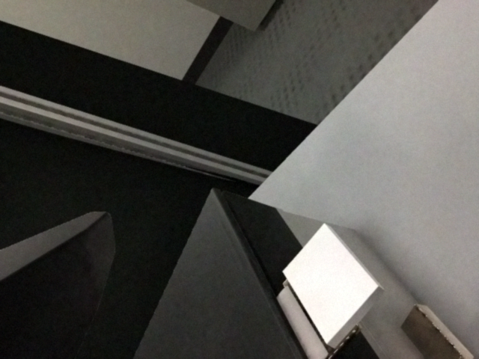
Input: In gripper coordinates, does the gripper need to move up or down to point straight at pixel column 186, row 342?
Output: down
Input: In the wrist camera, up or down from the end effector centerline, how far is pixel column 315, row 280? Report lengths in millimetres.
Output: 66mm down
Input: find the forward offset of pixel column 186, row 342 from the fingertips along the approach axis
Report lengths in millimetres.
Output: about 128mm
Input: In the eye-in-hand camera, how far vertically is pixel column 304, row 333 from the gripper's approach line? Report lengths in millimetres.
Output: 84mm down
